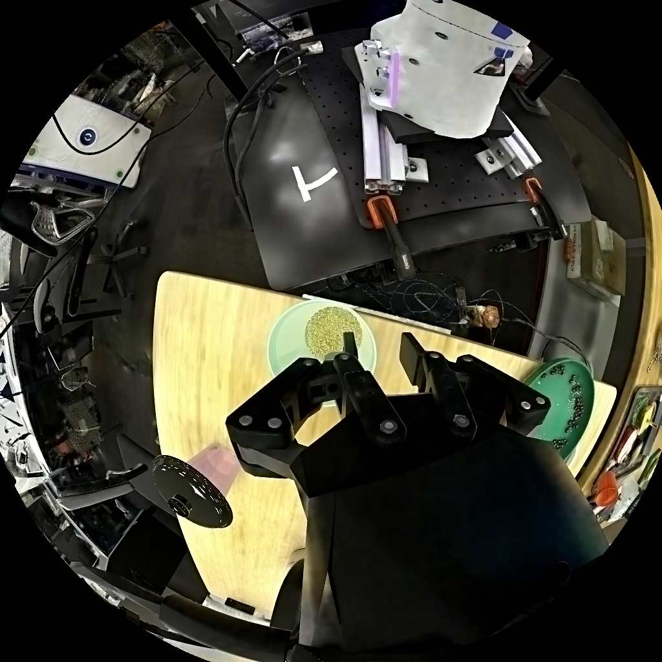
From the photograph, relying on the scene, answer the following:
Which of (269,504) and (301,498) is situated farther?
(269,504)

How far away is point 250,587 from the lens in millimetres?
391

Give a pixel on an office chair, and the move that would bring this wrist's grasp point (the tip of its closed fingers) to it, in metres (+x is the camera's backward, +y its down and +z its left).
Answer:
(81,217), offset (-0.431, -0.536, 1.192)

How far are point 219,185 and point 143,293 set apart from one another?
795 mm

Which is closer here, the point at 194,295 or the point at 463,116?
the point at 463,116

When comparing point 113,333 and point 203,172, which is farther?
point 113,333

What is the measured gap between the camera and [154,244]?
3.679 ft

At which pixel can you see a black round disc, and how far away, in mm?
(183, 477), 190 mm

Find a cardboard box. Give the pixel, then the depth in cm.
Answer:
[593, 253], 58.3 cm

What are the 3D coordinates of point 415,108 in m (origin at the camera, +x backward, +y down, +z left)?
(-0.169, -0.236, -0.089)

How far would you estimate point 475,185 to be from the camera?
24.6 cm

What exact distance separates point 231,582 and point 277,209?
3.143 feet

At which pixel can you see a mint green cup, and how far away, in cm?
(284,351), 19.3 cm

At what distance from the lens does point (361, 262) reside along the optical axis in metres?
0.294

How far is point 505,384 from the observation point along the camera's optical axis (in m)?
0.091

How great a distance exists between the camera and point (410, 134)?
0.193 meters

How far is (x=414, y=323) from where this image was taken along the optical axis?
972mm

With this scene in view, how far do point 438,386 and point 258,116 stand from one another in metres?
0.375

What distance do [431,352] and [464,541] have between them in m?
0.112

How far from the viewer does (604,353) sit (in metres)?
0.773

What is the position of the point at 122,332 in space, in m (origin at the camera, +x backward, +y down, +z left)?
(-1.258, 0.011, 1.458)
